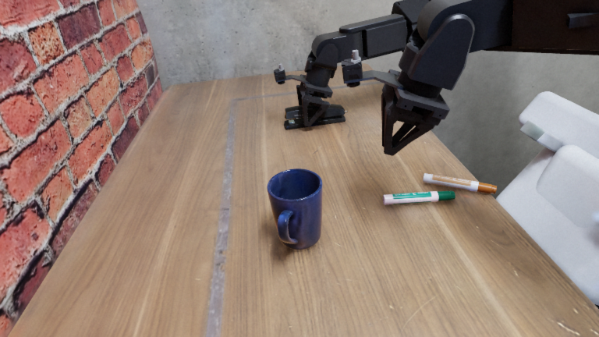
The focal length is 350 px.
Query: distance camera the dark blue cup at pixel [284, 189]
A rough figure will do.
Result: Seen from the camera, the dark blue cup at pixel [284, 189] lies at a depth of 22 inches.
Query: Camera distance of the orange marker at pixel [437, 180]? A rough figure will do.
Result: The orange marker at pixel [437, 180] has a depth from the camera of 25 inches.
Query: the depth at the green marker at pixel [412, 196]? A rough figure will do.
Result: The camera sees the green marker at pixel [412, 196] at a depth of 24 inches.
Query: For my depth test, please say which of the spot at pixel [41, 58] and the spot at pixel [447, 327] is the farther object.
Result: Between the spot at pixel [41, 58] and the spot at pixel [447, 327], the greater distance from the camera belongs to the spot at pixel [41, 58].
